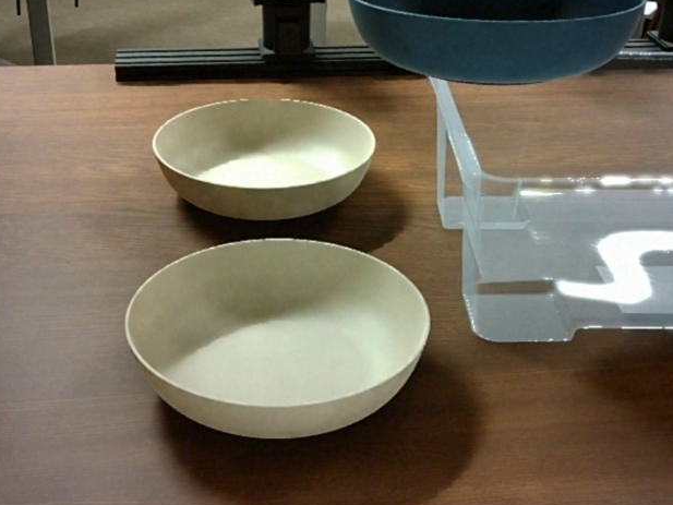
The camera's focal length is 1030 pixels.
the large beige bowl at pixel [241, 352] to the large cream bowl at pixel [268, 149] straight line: 34 cm.
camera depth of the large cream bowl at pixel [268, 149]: 102 cm.
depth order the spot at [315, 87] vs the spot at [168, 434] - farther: The spot at [315, 87].
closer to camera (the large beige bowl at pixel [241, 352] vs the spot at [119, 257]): The large beige bowl at pixel [241, 352].
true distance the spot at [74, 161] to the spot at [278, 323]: 35 cm.
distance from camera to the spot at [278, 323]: 75 cm.
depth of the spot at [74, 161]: 100 cm.
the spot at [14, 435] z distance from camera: 65 cm.
